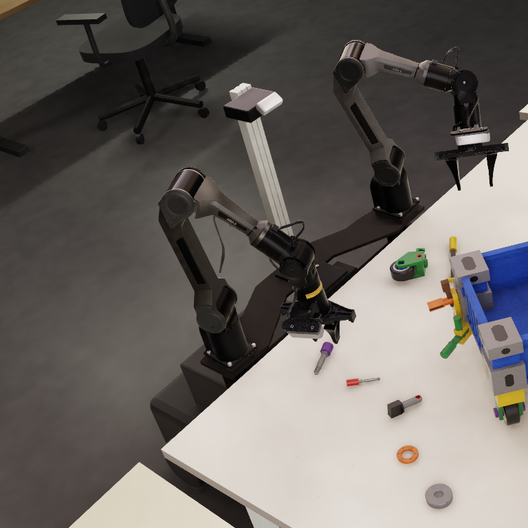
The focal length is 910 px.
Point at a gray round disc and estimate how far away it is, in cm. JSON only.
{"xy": [434, 501], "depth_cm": 154.7}
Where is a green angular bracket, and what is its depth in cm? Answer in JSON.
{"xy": [408, 259], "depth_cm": 206.2}
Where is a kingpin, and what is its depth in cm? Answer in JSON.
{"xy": [392, 407], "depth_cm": 172.1}
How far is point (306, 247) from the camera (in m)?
1.760
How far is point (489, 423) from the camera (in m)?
1.676
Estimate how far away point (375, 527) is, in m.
1.543
